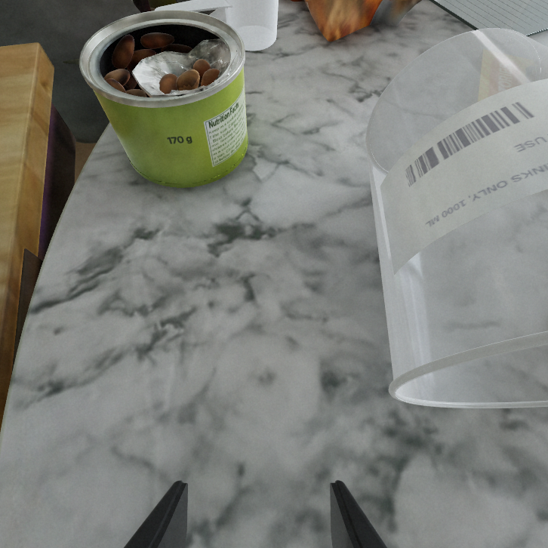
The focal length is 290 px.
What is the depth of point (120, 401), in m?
0.133
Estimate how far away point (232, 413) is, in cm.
13.2
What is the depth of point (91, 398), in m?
0.133
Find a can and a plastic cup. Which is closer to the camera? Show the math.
Can: pixel (201, 150), depth ~ 16.7 cm
Plastic cup: pixel (487, 221), depth ~ 7.6 cm
Compare the depths: 7.6 < 16.7
Closer to the camera: plastic cup
